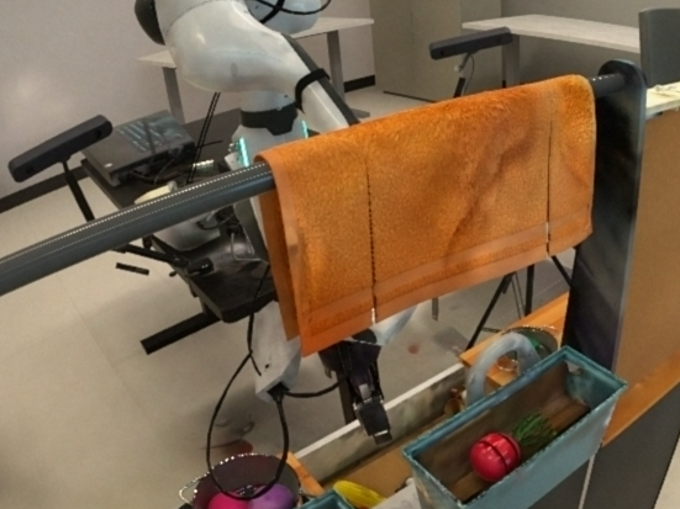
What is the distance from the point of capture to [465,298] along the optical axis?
84.51 inches

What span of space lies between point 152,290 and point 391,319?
210.2cm

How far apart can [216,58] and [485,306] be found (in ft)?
5.337

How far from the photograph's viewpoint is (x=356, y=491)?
2.695 ft

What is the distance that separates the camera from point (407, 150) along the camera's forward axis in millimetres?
418

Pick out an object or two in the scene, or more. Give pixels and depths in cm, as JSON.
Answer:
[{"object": "orange towel", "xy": [484, 201], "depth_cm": 47.9}, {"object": "tap spout", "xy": [489, 350], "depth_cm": 64.3}, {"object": "red toy", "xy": [489, 465], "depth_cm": 57.7}]

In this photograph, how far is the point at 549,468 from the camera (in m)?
0.608

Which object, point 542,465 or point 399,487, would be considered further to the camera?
point 399,487

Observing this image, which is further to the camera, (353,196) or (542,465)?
(542,465)

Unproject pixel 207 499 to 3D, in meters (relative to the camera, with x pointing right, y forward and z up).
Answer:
(-0.166, 0.680, -0.293)

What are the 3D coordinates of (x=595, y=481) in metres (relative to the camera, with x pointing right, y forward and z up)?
(0.390, 0.821, -0.347)

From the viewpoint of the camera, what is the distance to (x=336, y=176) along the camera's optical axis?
39.3cm

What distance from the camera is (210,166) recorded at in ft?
4.627

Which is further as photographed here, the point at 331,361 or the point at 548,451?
the point at 331,361

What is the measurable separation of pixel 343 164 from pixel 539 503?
578 millimetres

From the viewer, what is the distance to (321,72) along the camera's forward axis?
675 millimetres

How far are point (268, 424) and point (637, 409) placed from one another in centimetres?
114.3

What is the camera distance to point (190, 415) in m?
1.770
